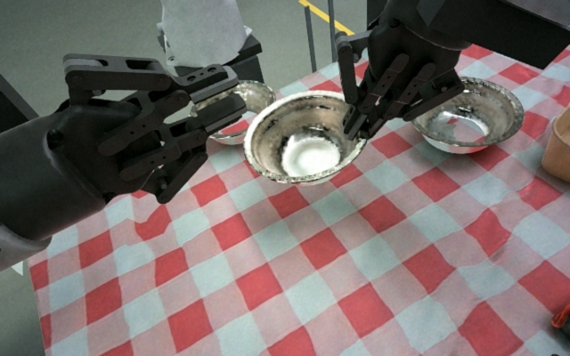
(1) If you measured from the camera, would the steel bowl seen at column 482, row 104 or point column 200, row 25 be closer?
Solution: The steel bowl seen at column 482, row 104
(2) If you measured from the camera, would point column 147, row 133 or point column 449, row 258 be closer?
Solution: Point column 147, row 133
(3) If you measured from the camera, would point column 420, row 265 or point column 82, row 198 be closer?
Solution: Point column 82, row 198
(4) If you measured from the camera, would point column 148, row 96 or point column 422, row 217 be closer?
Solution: Point column 148, row 96
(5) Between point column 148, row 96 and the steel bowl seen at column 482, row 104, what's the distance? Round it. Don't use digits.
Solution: Seventeen inches
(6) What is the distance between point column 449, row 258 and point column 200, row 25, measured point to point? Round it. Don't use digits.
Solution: Twenty-one inches
